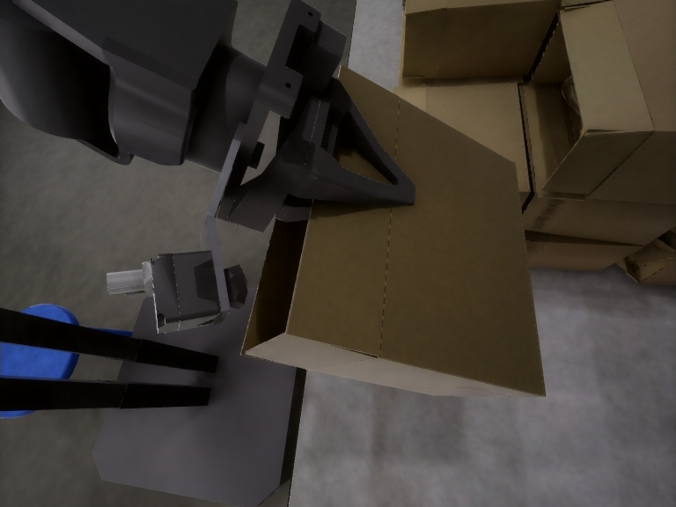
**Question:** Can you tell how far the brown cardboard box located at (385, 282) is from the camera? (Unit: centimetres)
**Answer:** 17.0 cm.

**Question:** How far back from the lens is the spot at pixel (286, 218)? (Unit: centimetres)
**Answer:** 18.0 cm.

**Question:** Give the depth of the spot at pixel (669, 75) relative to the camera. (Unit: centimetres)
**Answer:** 28.9 cm.

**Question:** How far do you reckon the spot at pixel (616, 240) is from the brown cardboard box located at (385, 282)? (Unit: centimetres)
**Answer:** 42.3 cm.

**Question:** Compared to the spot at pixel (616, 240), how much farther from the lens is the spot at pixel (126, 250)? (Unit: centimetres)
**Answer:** 118.0 cm.

